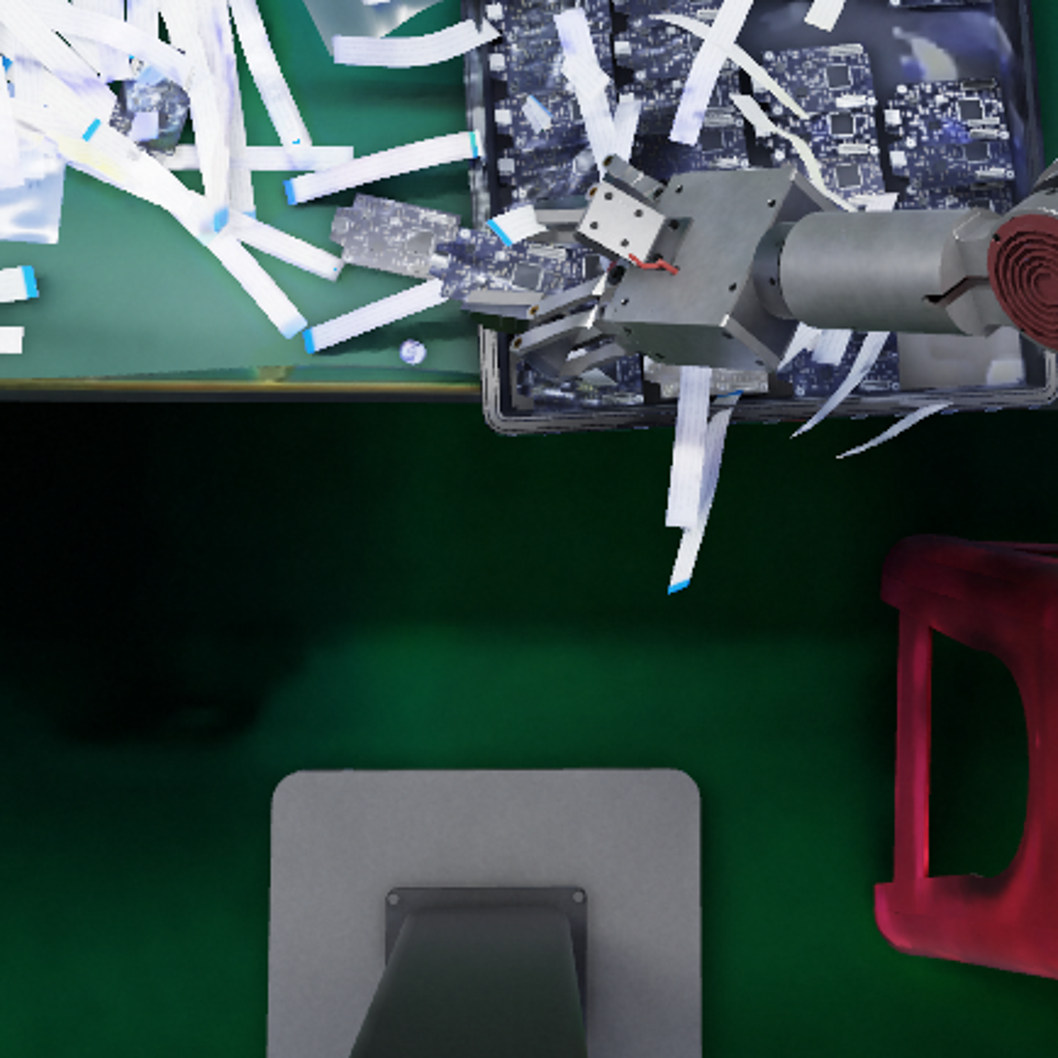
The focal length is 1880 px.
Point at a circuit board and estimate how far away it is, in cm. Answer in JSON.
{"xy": [393, 232], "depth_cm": 108.7}
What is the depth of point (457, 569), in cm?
192.2
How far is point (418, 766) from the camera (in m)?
1.898
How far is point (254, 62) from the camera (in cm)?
110.0
